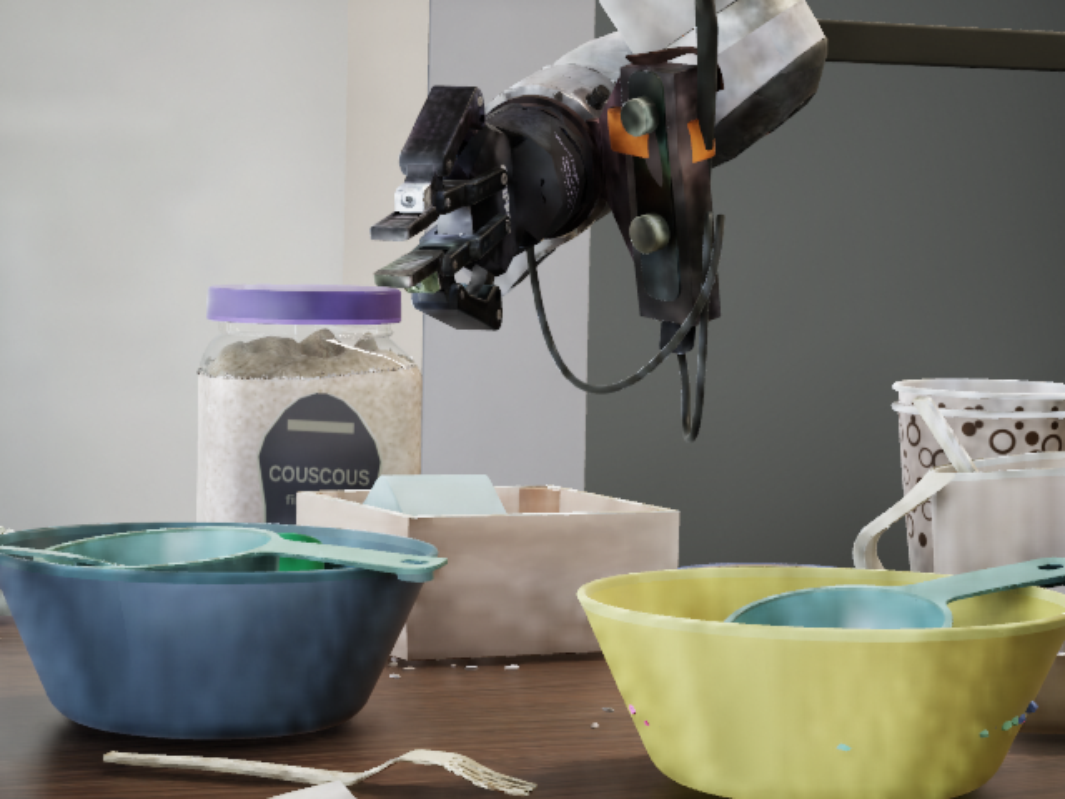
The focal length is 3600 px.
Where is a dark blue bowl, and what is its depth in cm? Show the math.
Pixel: (313, 655)
Opposite edges: (23, 643), (389, 655)
Apparent size = √((389 − 23)² + (655 − 643)²) = 366 px
Real size ≈ 13.7 cm
Depth = focal length × real size ÷ apparent size = 3600 × 13.7 ÷ 366 = 134.8 cm
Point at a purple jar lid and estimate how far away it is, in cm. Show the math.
Pixel: (320, 308)
Opposite edges: (206, 304), (401, 304)
Apparent size = 401 − 206 = 195 px
Real size ≈ 9.3 cm
Depth = focal length × real size ÷ apparent size = 3600 × 9.3 ÷ 195 = 171.7 cm
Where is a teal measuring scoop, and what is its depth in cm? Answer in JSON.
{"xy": [77, 558], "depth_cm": 132.7}
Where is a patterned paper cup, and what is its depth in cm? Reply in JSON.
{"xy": [1037, 400], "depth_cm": 152.6}
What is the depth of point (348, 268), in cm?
326.1
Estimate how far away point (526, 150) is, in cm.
190.4
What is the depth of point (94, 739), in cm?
133.7
